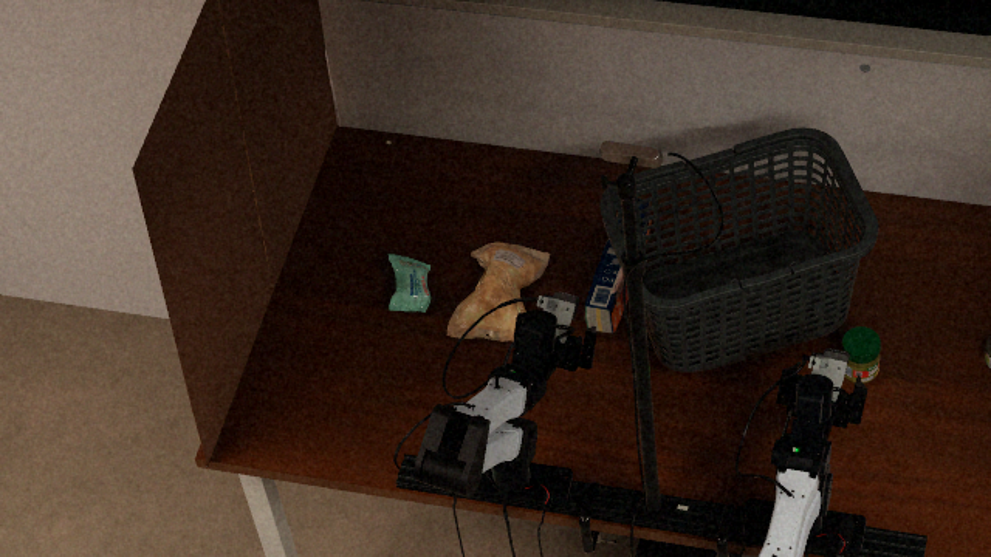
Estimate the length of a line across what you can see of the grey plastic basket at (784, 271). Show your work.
True size ≈ 36.2 cm
Edges: (724, 150), (783, 348)
Size in the image = √((783 − 724)² + (348 − 150)²) = 207 px
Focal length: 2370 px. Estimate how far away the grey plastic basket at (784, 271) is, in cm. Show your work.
Distance = focal length × true size / size in the image = 2370 × 36.2 / 207 = 414.5 cm
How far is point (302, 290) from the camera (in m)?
4.386
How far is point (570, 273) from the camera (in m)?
4.348
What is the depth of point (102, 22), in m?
4.574
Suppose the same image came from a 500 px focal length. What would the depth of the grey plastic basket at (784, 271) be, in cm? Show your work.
Distance = focal length × true size / size in the image = 500 × 36.2 / 207 = 87.4 cm
